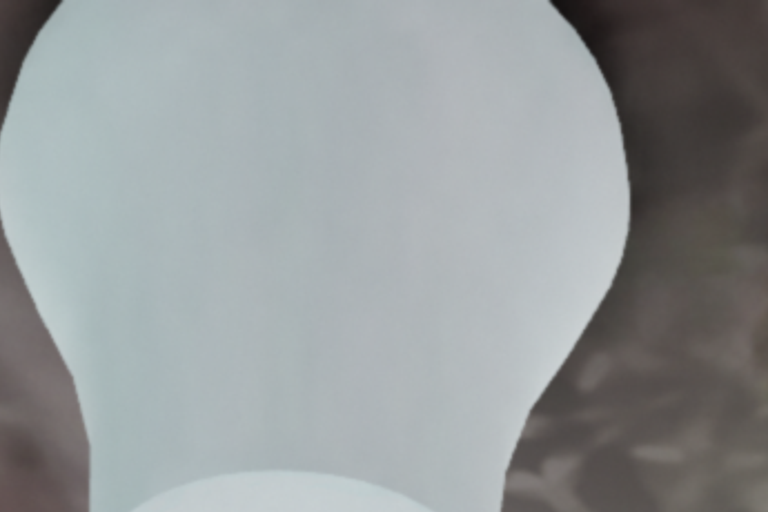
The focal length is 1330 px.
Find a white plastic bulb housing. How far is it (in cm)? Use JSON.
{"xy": [392, 323], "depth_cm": 9.5}
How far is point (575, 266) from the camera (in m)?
0.113
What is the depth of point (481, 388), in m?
0.100
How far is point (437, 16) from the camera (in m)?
0.103
